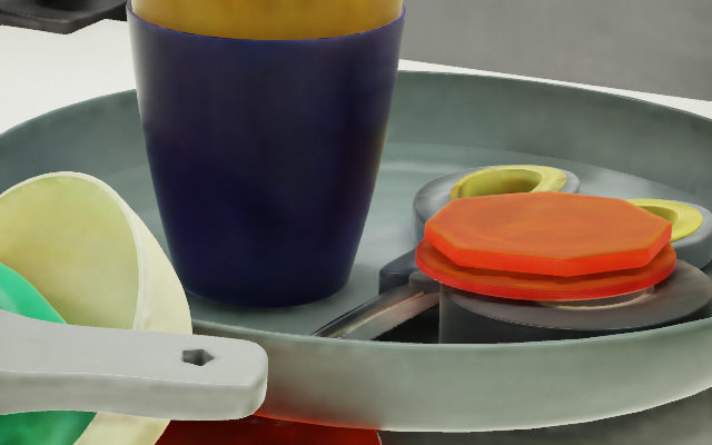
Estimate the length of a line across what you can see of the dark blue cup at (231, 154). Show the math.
Physical size ≈ 6.4 cm
Edge pixels: (146, 153), (381, 156)
Apparent size = √((381 − 146)² + (156 − 153)²) = 235 px
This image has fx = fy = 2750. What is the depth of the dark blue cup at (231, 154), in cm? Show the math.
Depth = focal length × physical size / apparent size = 2750 × 6.4 / 235 = 74.9 cm
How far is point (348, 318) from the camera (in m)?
0.725
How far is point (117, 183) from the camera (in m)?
0.841
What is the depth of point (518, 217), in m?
0.746
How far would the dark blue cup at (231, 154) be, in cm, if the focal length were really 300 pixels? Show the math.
Depth = focal length × physical size / apparent size = 300 × 6.4 / 235 = 8.2 cm
